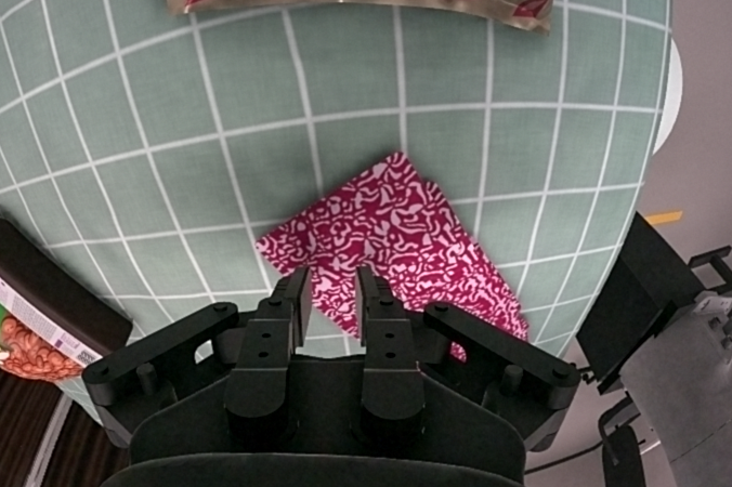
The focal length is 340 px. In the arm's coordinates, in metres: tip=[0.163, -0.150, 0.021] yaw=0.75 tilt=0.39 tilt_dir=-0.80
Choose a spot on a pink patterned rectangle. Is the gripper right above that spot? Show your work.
Pink patterned rectangle: pixel (395, 237)
Where the gripper would land: (333, 262)
Error right in the picture ≈ 0.031 m
Error up in the picture ≈ 0.015 m
Picture right, in the arm's axes = (cos(yaw), sin(yaw)) = (cos(0.75), sin(0.75)) = (0.732, 0.682)
Picture up, in the arm's axes = (-sin(yaw), cos(yaw)) = (-0.682, 0.732)
Move = error right × picture right + error up × picture up = 0.031 × (0.732, 0.682) + 0.015 × (-0.682, 0.732) = (0.012, 0.032) m
Goal = tip + move = (0.163, -0.150) + (0.012, 0.032) = (0.175, -0.118) m
Distance to move = √(0.012² + 0.032²) = 0.034 m
Lined up (within 0.02 m)? 0.034 ≥ 0.02, so no
